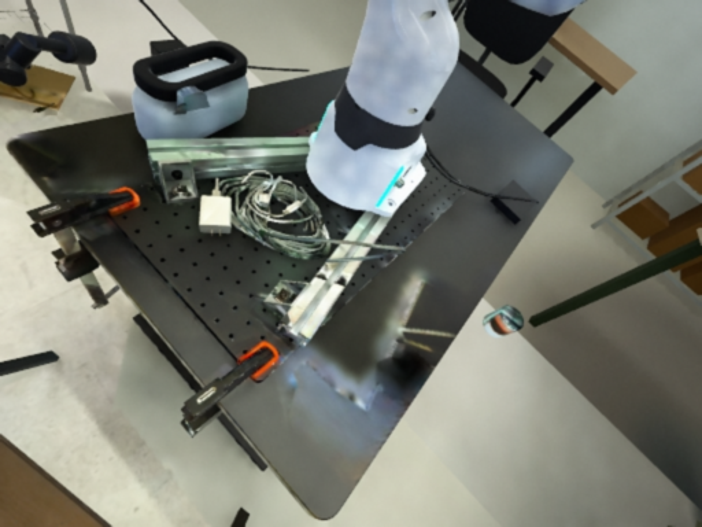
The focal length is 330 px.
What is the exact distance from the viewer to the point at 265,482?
92.2 cm

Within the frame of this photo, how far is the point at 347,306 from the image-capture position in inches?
18.64

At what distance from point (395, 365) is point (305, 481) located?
0.581 ft

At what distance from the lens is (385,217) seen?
1.705ft

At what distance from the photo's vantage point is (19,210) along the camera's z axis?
1.045 metres

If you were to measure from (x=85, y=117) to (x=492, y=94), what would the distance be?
1.547 m

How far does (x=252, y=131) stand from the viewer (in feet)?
1.930

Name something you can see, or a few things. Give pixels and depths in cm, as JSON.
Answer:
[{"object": "white power adapter", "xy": [211, 216], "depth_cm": 42.9}, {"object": "coiled grey cable", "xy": [265, 184], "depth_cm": 48.1}]

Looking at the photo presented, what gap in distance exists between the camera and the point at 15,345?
2.870 ft

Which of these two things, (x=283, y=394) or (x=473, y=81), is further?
(x=473, y=81)

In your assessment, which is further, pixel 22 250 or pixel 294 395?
pixel 22 250

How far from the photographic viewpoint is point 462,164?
0.796 meters

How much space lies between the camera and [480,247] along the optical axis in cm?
65.5

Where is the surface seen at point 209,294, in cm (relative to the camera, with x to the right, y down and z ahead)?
(-17.2, 3.7, 39.8)

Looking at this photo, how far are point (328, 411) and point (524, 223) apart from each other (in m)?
0.628

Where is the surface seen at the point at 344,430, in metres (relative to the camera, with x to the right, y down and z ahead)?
(-0.007, 0.196, 0.386)

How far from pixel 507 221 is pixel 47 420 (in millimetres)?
1221

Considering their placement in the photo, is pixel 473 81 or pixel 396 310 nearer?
pixel 396 310
